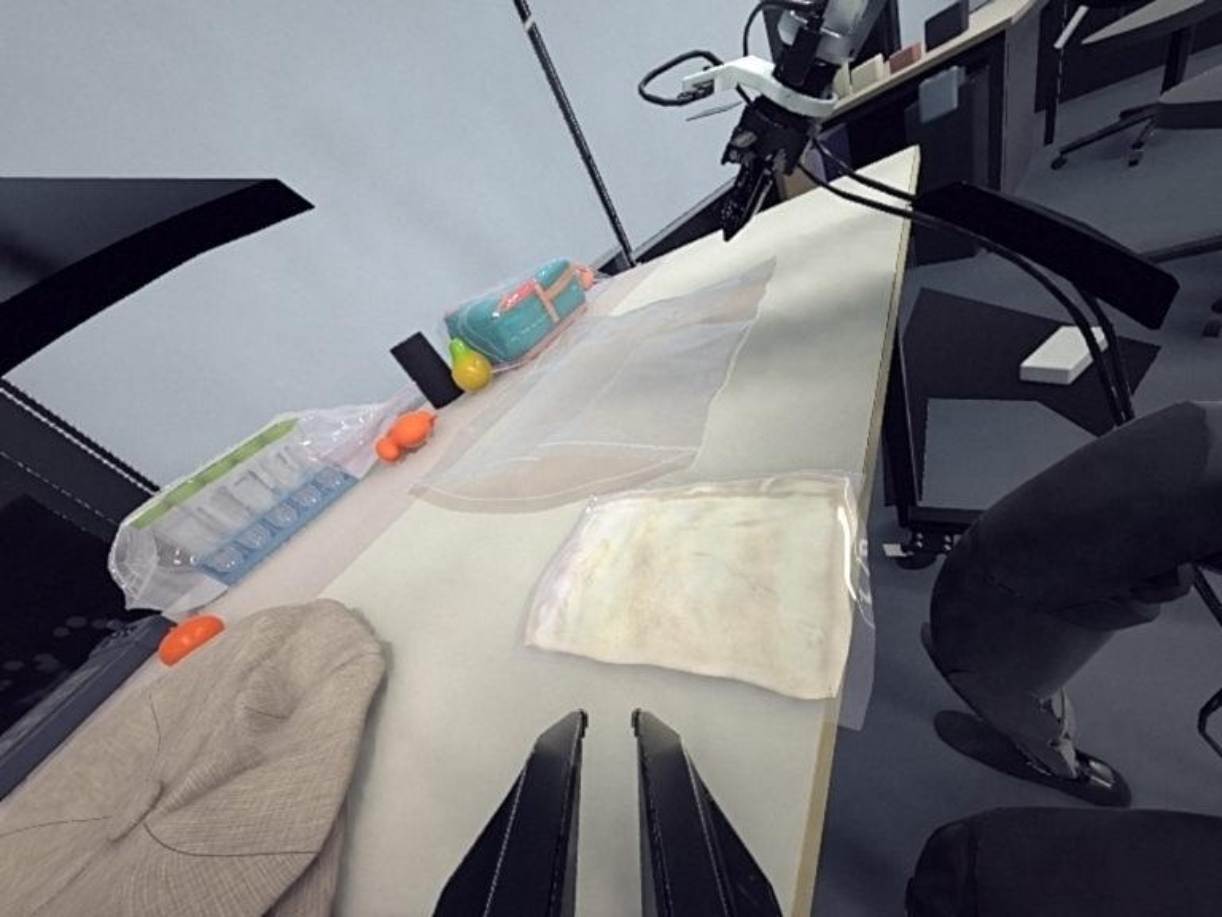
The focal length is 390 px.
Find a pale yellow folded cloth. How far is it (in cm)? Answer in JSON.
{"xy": [762, 562], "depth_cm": 15.0}
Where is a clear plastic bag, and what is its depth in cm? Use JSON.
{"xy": [560, 441], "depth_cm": 25.8}
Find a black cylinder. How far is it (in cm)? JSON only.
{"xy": [443, 382], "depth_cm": 69.5}
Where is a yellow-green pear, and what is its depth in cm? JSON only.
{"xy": [463, 360], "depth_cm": 65.0}
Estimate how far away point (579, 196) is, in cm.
135.4
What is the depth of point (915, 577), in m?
0.856
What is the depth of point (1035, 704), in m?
0.405
